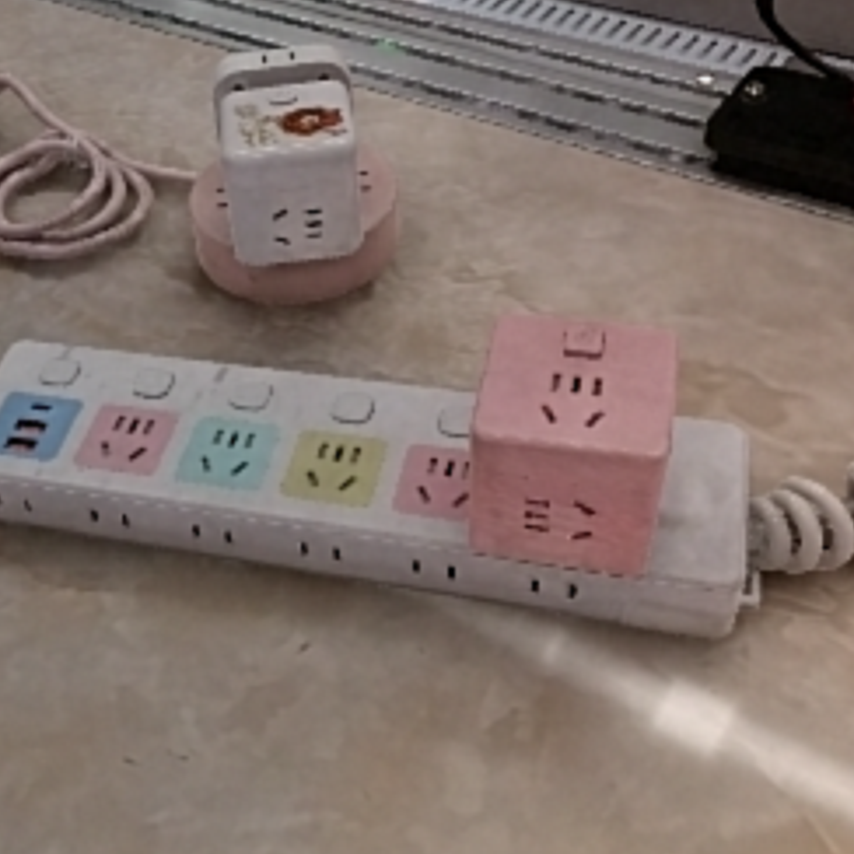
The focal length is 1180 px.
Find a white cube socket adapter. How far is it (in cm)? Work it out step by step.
Position in the image: (271, 152)
Edge pixels: (281, 87), (300, 258)
Span in pixels = √((300 − 281)² + (258 − 87)²) = 172 px
True span ≈ 7.4 cm
Depth = focal length × true span ÷ span in pixels = 1180 × 7.4 ÷ 172 = 50.8 cm
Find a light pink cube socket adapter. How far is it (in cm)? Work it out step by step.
Position in the image: (582, 407)
Edge pixels: (552, 563), (586, 322)
Span in pixels = √((586 − 552)² + (563 − 322)²) = 243 px
True span ≈ 8.1 cm
Depth = focal length × true span ÷ span in pixels = 1180 × 8.1 ÷ 243 = 39.3 cm
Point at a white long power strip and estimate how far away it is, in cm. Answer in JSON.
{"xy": [309, 439], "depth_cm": 45.3}
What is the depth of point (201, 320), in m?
0.557
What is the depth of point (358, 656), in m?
0.420
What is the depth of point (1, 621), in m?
0.449
